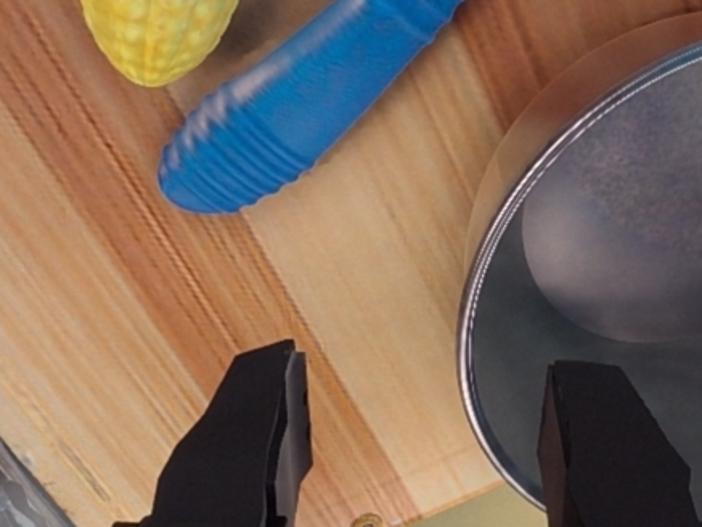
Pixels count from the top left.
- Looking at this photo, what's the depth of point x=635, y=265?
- ~232 mm.
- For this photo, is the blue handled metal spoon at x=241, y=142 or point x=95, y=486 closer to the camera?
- The blue handled metal spoon at x=241, y=142.
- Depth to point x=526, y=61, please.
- ~206 mm.
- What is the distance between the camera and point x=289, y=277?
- ~228 mm.
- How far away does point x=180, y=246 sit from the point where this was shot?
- ~223 mm.
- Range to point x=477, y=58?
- ~205 mm.
